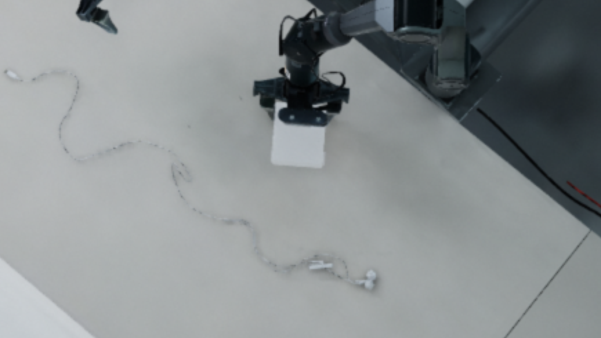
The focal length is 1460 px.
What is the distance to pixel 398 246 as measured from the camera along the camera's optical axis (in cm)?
254.7

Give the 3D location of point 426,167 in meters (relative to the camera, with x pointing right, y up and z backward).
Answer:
(0.222, 0.002, -2.573)

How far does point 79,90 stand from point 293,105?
41.7 cm

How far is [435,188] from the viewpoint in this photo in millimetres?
2567

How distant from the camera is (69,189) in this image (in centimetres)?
256.4

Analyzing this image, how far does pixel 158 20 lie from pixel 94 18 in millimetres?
221

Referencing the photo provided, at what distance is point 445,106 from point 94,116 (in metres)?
0.620

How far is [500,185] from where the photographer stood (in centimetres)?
256.8

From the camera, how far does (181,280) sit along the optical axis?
2.535 m

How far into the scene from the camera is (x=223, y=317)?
8.277 feet

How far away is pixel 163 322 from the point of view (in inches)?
99.27

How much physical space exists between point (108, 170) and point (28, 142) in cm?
15.0

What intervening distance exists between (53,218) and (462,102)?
74.5 cm

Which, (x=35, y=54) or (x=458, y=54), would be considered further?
(x=35, y=54)

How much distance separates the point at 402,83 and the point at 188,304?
0.544m

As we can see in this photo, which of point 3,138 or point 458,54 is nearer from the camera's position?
point 458,54

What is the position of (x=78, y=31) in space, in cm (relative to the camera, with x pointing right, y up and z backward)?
(-39.7, 24.7, -261.8)

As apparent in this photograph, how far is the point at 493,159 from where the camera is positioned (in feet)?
8.453

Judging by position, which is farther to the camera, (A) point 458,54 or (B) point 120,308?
(B) point 120,308

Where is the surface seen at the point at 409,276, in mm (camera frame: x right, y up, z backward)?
(190, -188, -2537)

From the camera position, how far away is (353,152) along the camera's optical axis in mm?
2578
